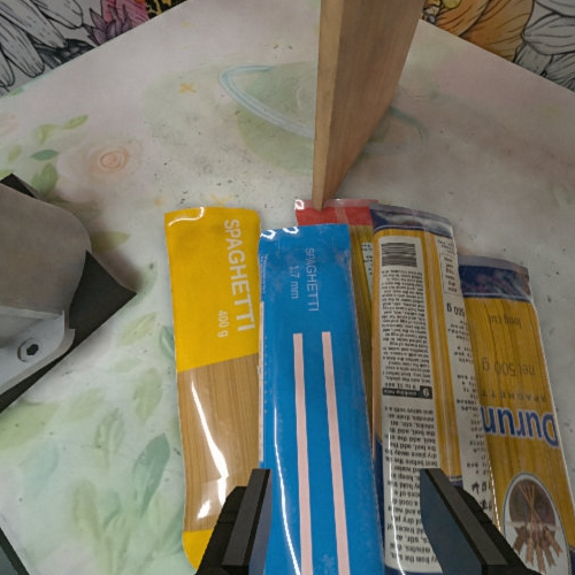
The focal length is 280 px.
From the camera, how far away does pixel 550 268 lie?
0.247 m

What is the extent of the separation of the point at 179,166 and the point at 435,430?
334mm

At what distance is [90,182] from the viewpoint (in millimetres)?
306

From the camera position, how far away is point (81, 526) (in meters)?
0.219

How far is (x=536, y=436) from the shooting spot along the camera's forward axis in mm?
185

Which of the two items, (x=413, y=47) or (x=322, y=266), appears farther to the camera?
(x=413, y=47)

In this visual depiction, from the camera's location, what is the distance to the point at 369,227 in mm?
256

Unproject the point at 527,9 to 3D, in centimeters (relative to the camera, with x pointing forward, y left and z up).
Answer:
(30.4, -31.5, 36.6)

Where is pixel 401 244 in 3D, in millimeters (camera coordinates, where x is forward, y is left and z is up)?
(217, -95, 38)

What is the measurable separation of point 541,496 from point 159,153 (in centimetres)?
43.8

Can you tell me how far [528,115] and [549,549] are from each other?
0.422m

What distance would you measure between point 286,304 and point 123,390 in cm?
15.1

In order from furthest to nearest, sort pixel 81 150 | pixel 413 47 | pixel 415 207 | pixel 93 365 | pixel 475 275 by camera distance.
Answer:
pixel 413 47 > pixel 81 150 > pixel 415 207 > pixel 93 365 > pixel 475 275

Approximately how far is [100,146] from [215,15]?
27.5cm

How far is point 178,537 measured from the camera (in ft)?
0.696

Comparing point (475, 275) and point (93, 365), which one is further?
point (93, 365)

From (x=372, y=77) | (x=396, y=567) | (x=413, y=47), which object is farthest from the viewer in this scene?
(x=413, y=47)

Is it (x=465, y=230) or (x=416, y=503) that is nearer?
(x=416, y=503)

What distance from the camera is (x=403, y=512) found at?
16.6 centimetres

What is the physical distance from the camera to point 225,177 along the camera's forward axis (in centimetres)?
29.9

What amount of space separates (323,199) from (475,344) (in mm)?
173

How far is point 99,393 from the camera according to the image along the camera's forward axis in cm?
24.3

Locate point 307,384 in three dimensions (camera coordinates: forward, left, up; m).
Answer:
(0.185, -0.015, -0.060)
